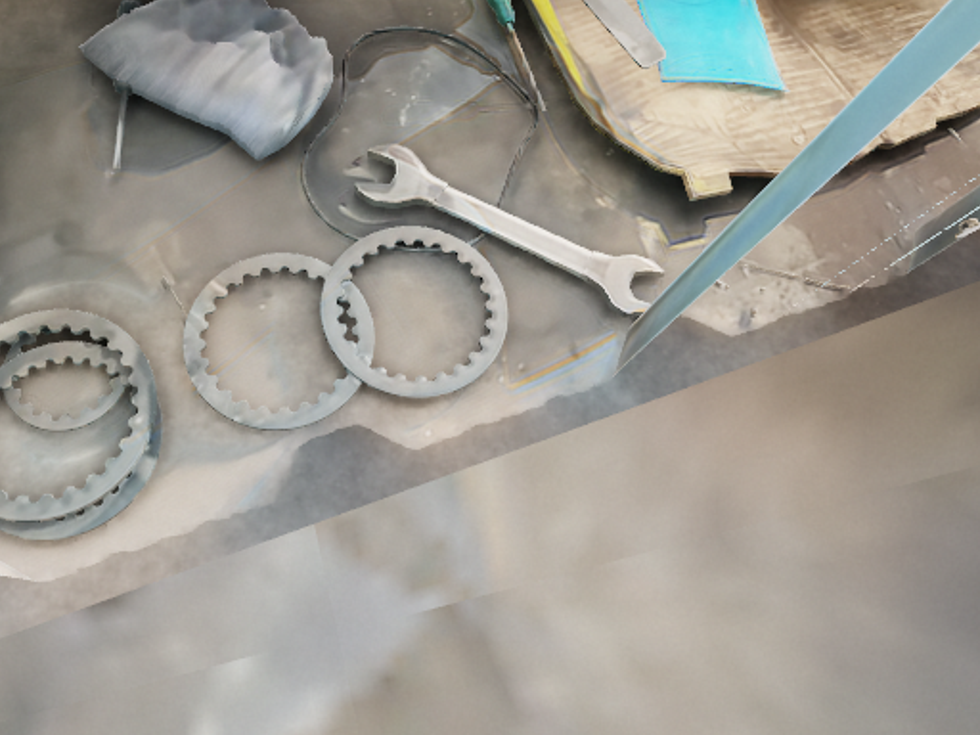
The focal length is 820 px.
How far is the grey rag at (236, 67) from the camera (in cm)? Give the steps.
True size ≈ 14.1 cm
Edges: (141, 7), (311, 116)
Size in pixels = sqrt((311 - 141)^2 + (116 - 7)^2) = 202 px
Distance from the camera = focal length * true size / size in pixels = 820 * 14.1 / 202 = 57.2 cm
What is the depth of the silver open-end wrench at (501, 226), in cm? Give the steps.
True size ≈ 17.0 cm
Edges: (392, 178), (629, 283)
Size in pixels = sqrt((629 - 392)^2 + (283 - 178)^2) = 259 px
Distance from the camera = focal length * true size / size in pixels = 820 * 17.0 / 259 = 53.8 cm
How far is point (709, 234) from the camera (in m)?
0.550
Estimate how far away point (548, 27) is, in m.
0.590
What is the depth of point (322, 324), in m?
0.507
